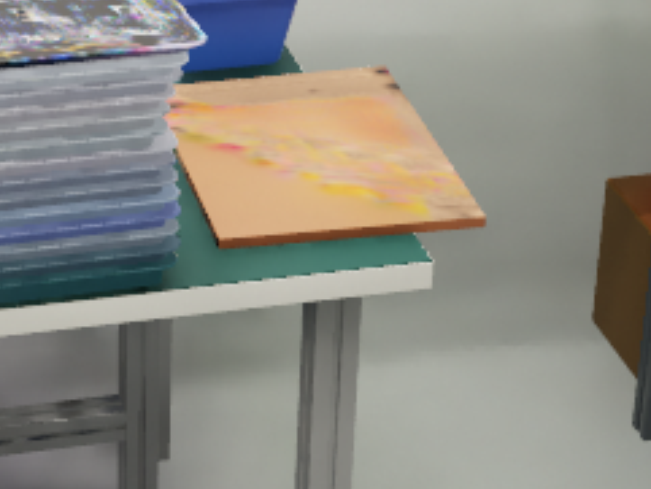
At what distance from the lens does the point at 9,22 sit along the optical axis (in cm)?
199.6

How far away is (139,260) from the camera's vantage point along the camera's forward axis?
6.880 ft

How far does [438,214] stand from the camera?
2.216 m

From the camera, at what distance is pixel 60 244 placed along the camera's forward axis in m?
2.057

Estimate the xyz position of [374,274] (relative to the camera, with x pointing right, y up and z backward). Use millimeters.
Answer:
(39, -24, -2157)

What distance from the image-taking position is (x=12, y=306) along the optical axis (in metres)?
2.075

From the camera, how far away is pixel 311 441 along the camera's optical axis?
2.321m

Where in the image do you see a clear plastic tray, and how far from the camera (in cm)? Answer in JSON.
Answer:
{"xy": [101, 244], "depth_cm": 207.9}

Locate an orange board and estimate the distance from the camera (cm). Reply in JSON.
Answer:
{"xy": [247, 141], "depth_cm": 231.9}

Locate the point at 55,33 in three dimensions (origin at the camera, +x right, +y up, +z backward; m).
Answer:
(-0.201, 0.157, -1.982)

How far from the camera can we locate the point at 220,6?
2420 millimetres

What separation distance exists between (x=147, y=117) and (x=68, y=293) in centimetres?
17.0

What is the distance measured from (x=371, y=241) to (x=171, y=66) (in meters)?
0.284

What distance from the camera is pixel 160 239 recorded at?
209.5cm
